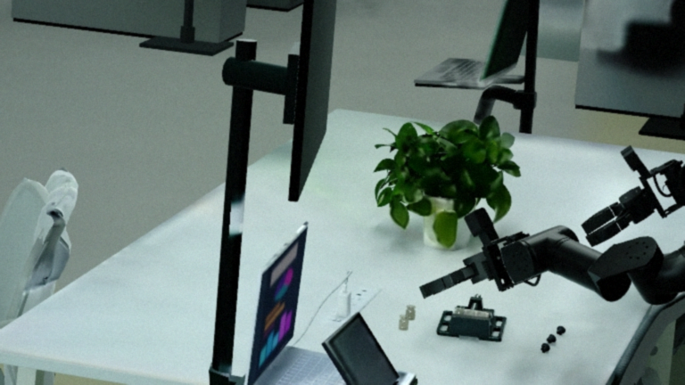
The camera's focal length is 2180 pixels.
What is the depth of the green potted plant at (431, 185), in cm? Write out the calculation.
Actual size ~ 31.2 cm
Opposite edges: (374, 190), (503, 180)
Size in the image = sqrt((503 - 374)**2 + (190 - 180)**2) = 129 px
Distance = focal length * actual size / size in the image = 2180 * 31.2 / 129 = 527.3 cm
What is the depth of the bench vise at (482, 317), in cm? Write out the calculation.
Actual size ~ 13.7 cm
Opposite edges: (442, 313), (506, 320)
Size in the image = sqrt((506 - 442)**2 + (320 - 313)**2) = 64 px
Distance = focal length * actual size / size in the image = 2180 * 13.7 / 64 = 466.7 cm
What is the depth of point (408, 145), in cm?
507.9
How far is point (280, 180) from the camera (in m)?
5.659
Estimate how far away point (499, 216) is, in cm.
516.3
